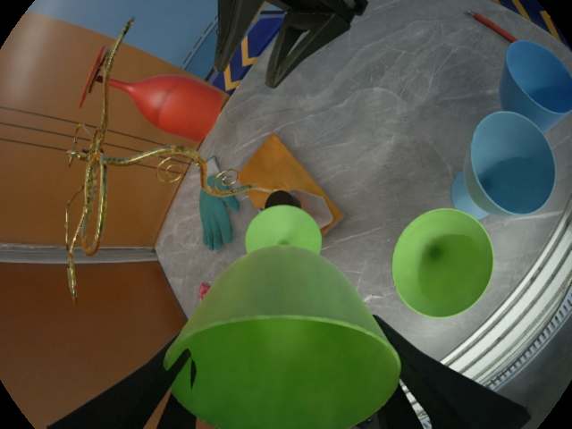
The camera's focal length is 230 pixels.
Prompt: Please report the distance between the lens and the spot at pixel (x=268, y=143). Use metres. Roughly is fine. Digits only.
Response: 0.42

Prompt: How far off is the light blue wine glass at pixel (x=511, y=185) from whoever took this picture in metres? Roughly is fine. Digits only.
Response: 0.15

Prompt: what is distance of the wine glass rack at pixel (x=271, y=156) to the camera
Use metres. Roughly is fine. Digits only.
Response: 0.41

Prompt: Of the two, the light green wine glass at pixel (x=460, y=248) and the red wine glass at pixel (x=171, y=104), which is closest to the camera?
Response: light green wine glass

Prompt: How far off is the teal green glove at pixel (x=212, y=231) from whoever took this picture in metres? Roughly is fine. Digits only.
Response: 0.50

